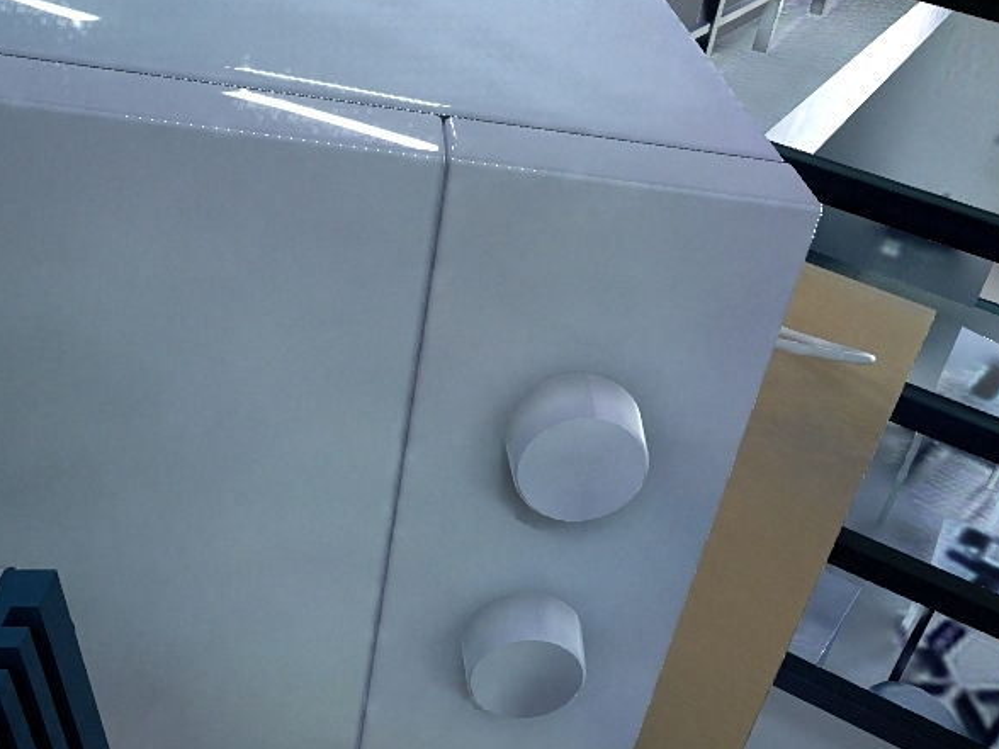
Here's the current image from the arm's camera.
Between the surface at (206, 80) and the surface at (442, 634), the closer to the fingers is the surface at (206, 80).
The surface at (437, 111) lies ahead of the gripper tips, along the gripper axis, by 20.7 centimeters.
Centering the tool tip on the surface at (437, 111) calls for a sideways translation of 2.7 centimeters left.
